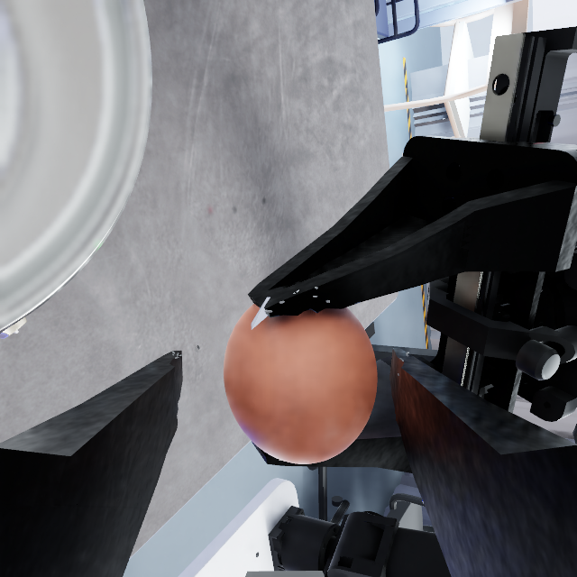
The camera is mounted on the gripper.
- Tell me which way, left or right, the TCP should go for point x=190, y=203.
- That's left.
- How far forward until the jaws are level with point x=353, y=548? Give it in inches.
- Roughly 8.5 in.
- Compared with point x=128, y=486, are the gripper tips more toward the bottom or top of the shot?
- The gripper tips are closer to the top edge than point x=128, y=486.
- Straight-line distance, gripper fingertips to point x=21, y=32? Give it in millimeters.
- Looks like 212 mm.
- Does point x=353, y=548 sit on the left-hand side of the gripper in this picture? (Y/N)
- N
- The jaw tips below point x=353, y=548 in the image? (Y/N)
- N.
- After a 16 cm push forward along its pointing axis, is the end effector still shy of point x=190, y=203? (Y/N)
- Y
